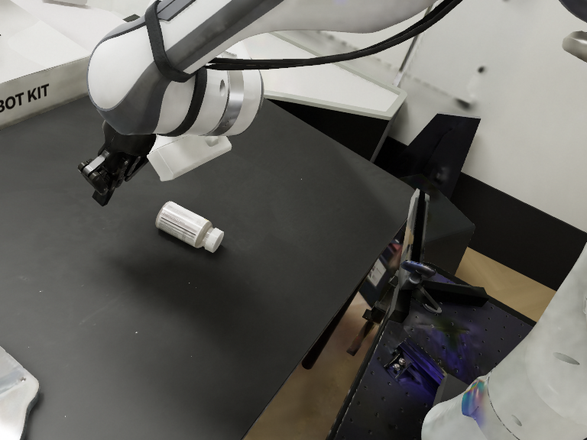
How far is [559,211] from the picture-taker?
2059mm

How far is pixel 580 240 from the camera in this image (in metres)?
2.08

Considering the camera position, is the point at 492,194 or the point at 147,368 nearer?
the point at 147,368

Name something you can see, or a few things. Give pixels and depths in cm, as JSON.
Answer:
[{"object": "white bottle", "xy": [192, 235], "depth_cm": 86.2}]

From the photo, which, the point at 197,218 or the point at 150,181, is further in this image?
the point at 150,181

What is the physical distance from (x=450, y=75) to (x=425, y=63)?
10.2cm

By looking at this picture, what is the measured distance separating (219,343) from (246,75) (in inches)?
16.20

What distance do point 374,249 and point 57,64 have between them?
0.71 meters

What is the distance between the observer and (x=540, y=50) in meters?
1.76

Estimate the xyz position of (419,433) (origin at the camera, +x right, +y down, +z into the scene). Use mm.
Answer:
(182, 308, 756)

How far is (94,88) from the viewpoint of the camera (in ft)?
1.57

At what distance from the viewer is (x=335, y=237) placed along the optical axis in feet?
3.31

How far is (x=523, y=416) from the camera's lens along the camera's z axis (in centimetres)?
55.2

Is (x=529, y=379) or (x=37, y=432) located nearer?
(x=529, y=379)

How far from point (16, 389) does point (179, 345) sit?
0.691 ft

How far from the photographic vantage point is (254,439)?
1442 mm

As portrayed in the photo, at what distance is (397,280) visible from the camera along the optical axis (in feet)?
3.06

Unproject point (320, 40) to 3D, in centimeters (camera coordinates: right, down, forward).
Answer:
(10.5, -69.6, 203.9)
